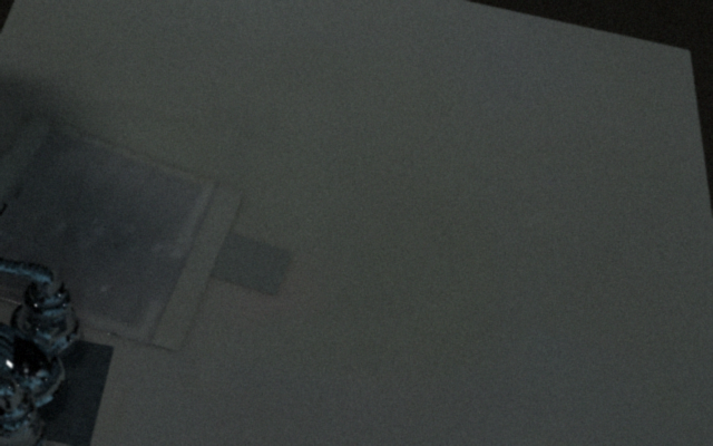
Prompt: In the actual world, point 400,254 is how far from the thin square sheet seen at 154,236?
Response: around 22.1 cm

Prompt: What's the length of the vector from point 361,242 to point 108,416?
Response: around 29.0 cm

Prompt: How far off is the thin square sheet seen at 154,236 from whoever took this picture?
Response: around 111.5 cm

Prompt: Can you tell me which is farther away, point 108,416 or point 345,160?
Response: point 345,160

